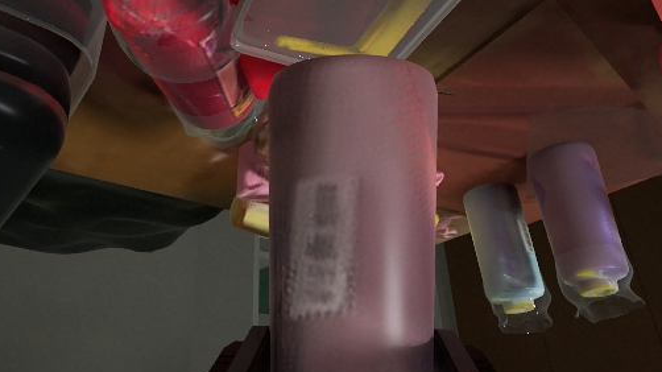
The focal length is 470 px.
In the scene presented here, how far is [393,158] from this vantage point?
12.7 cm

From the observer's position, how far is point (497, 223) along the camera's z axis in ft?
1.44

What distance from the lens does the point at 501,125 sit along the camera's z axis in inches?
14.37

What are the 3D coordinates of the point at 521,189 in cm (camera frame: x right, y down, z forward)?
(19.2, 0.3, 47.6)

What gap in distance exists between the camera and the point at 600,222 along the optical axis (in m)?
0.36

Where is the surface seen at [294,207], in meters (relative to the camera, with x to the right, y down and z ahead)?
(-0.010, 0.006, 0.130)

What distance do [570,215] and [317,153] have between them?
12.06 inches

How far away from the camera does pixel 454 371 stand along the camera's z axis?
0.12 m

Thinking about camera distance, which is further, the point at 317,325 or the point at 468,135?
the point at 468,135

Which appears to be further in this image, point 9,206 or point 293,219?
point 9,206

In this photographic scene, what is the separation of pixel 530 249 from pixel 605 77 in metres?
0.17

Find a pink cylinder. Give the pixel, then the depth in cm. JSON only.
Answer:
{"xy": [336, 275], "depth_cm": 12.3}

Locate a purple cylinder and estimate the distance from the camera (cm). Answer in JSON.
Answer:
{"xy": [587, 256], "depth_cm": 34.9}

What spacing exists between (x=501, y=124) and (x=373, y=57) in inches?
10.37

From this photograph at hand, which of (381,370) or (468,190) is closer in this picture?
(381,370)

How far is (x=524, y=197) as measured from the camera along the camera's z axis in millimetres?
494

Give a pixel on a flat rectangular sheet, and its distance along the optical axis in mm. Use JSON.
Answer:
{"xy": [646, 152], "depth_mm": 413}

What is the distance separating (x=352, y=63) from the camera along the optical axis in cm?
12.8

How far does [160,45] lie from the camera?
0.19 metres

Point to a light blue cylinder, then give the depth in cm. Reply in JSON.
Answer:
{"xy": [505, 275], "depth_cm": 41.8}

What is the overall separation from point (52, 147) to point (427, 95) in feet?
0.54
